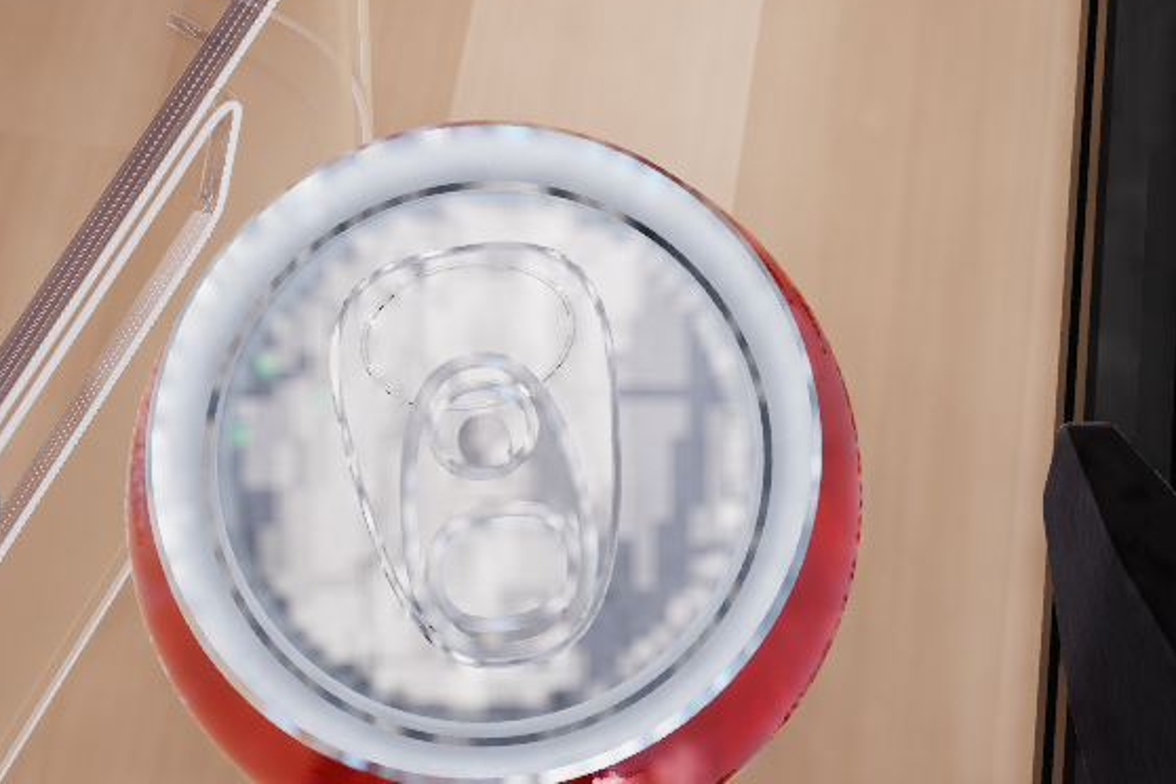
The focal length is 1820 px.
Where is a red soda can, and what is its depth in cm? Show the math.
Pixel: (570, 452)
Opposite edges: (128, 452), (859, 452)
Apparent span = 859 - 128 = 731 px
Actual span ~ 6.1 cm
Depth = focal length * actual span / apparent span = 1820 * 6.1 / 731 = 15.2 cm
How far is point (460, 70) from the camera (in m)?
0.291
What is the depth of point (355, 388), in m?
0.151
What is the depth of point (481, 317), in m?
0.153
